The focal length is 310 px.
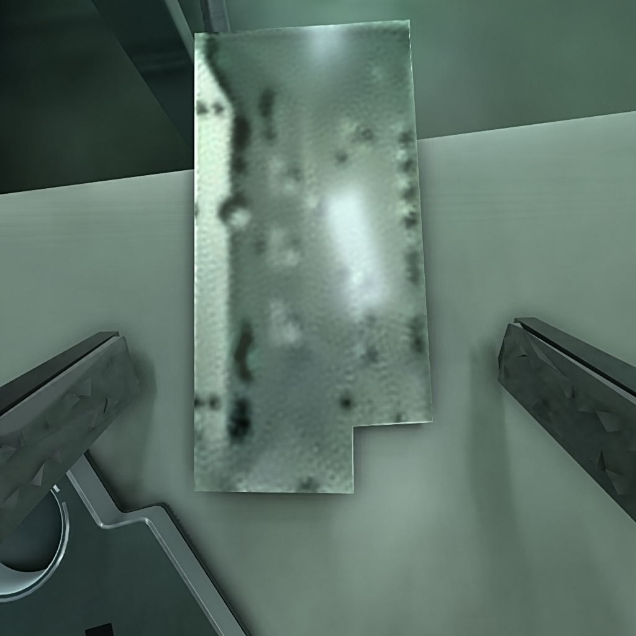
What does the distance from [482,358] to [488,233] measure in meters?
0.035

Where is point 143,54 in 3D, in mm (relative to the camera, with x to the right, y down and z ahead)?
(-165, -249, 296)

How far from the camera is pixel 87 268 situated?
0.089m

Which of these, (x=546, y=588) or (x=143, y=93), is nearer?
(x=546, y=588)

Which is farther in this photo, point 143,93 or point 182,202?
point 143,93

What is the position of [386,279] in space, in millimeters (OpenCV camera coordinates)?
(17, -10, 79)

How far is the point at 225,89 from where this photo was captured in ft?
0.281

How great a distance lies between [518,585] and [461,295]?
0.073 meters

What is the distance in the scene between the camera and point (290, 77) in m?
0.086

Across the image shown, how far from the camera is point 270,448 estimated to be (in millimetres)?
75

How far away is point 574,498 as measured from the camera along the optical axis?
0.079 metres

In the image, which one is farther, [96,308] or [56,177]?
[56,177]

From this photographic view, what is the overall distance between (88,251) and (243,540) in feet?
0.293

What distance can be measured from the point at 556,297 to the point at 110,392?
0.112 m

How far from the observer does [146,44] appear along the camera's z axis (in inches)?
11.32

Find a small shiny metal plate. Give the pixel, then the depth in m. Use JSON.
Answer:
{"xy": [333, 281], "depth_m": 0.079}

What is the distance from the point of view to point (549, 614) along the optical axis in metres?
0.077

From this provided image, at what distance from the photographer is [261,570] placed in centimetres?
7.9
